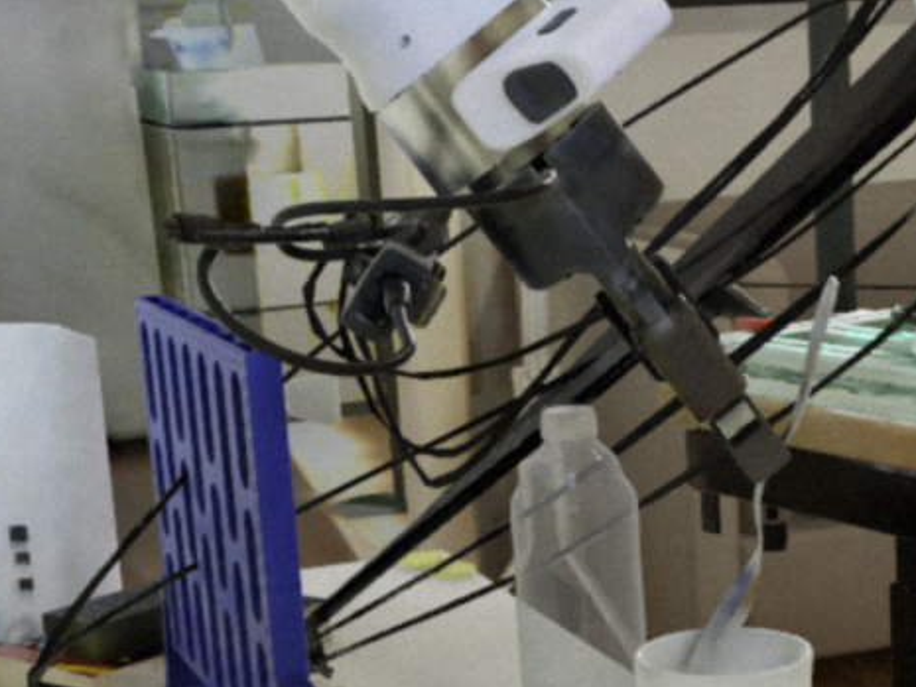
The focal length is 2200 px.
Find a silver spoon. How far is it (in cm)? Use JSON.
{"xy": [737, 593], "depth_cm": 102.4}
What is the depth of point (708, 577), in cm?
298.9
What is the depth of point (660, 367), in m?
0.917
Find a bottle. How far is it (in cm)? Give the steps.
Position in the image: (560, 522)
Endpoints: (518, 621), (644, 613)
Size in pixels = √((644 − 518)² + (621 − 613)²) = 126 px
True size ≈ 6.3 cm
Distance = focal length × true size / size in pixels = 2200 × 6.3 / 126 = 110.0 cm
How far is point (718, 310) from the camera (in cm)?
172.1
